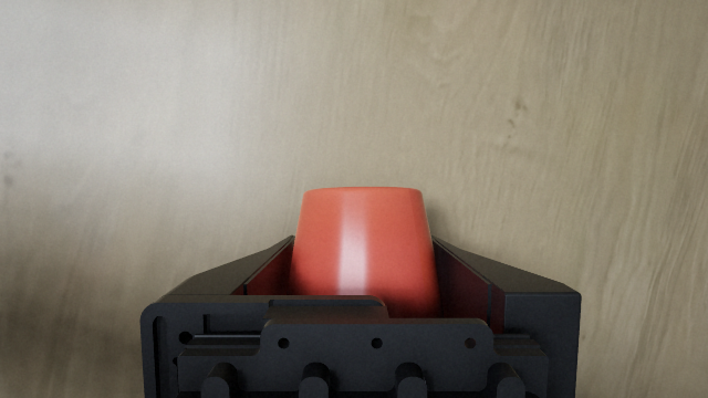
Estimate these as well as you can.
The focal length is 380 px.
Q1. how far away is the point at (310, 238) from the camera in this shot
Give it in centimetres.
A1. 14.1 cm

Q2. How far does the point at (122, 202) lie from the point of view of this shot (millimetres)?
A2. 183 mm

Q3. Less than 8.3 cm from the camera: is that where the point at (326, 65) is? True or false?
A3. false

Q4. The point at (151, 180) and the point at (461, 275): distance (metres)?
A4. 0.151 m

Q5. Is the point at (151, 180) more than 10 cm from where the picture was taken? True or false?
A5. true

